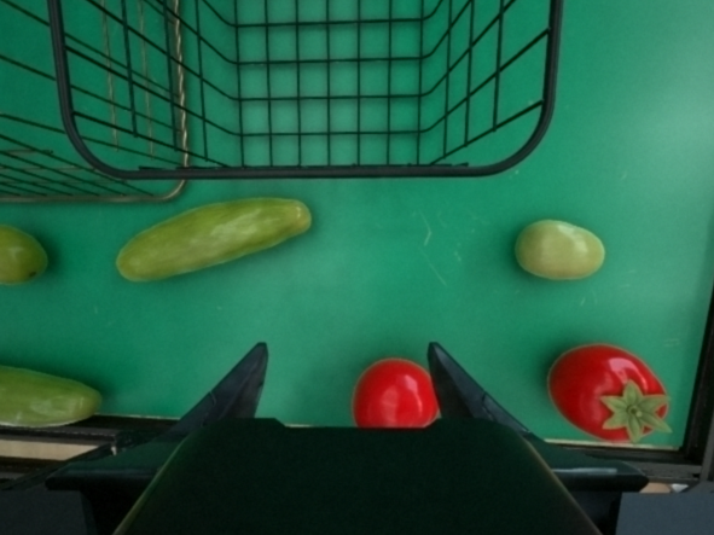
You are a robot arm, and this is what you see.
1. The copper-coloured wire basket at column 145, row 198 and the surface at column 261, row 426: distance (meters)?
0.292 meters
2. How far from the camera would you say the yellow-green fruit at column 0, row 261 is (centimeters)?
22.5 centimeters
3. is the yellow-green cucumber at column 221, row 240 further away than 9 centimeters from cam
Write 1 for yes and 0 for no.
1
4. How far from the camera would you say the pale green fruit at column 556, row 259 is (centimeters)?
21.6 centimeters
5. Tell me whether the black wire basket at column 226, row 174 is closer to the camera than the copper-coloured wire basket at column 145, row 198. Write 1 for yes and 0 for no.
1
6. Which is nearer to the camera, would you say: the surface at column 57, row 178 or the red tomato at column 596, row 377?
The red tomato at column 596, row 377
